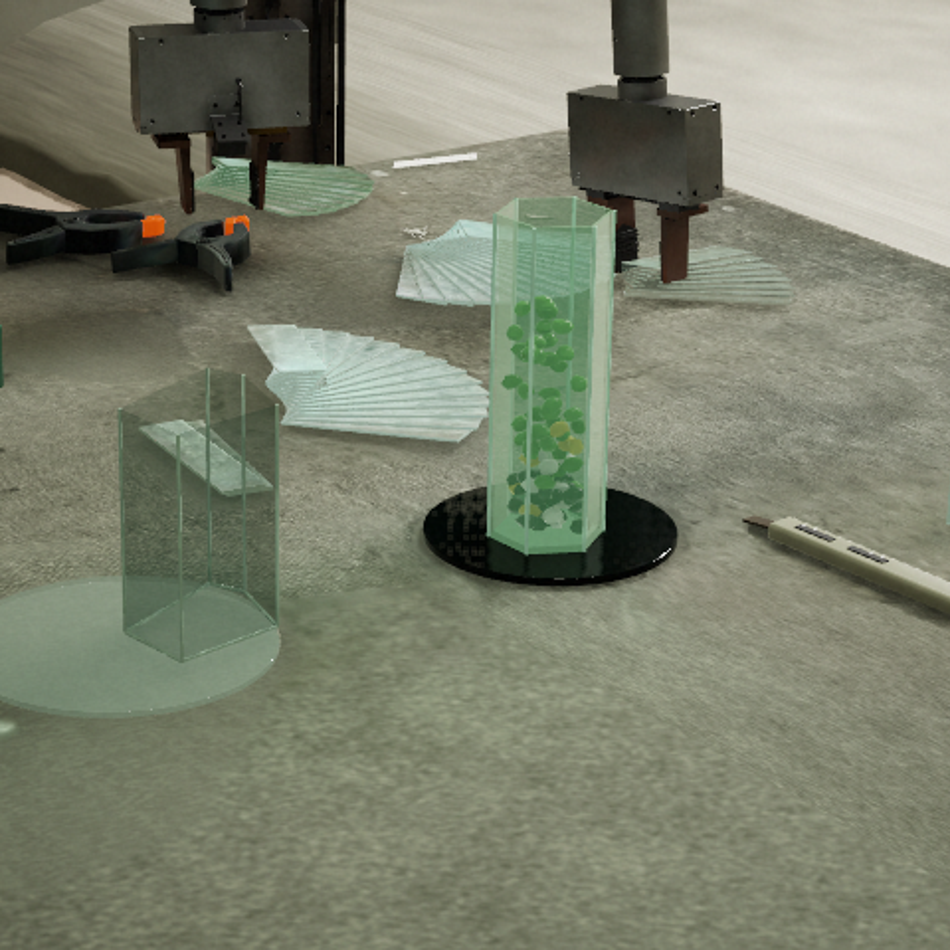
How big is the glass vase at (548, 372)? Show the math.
Actual size ≈ 24.0 cm
Opposite edges: (542, 553), (555, 198)
Apparent size = √((555 - 542)² + (553 - 198)²) = 355 px
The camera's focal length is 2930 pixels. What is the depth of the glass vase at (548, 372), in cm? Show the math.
Distance from the camera = focal length · actual size / apparent size = 2930 · 24.0 / 355 = 198.1 cm
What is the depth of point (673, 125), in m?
2.450
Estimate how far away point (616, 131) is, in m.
2.502
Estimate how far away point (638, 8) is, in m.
2.453
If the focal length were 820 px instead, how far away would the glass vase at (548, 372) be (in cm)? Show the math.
Distance from the camera = focal length · actual size / apparent size = 820 · 24.0 / 355 = 55.4 cm
